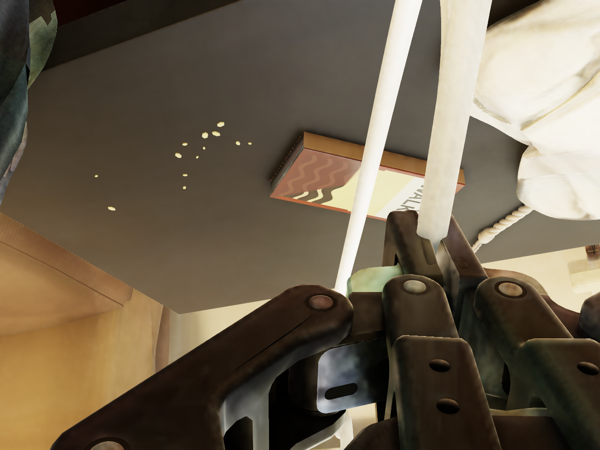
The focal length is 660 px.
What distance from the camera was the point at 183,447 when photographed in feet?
0.28

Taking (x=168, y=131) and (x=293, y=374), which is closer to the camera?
(x=293, y=374)

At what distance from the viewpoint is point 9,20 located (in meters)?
0.43

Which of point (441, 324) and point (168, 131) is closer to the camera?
point (441, 324)

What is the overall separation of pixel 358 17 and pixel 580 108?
7.52 inches

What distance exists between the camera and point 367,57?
1.806 ft

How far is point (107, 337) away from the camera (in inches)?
43.94

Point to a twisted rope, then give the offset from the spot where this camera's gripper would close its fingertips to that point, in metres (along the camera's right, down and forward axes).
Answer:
(494,231), offset (0.208, 0.002, 0.635)

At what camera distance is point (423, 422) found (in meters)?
0.08

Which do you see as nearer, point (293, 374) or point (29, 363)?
point (293, 374)

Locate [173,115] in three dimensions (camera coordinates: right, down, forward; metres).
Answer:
(-0.120, -0.103, 0.620)

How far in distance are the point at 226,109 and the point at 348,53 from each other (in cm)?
13.2

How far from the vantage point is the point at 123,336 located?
3.697 ft

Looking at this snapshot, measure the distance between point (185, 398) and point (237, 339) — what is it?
0.052 feet

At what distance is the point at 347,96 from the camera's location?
1.954 ft

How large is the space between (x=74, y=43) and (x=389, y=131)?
299 millimetres

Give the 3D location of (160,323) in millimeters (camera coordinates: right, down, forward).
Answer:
(-265, 186, 1244)

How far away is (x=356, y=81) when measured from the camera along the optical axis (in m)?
0.58
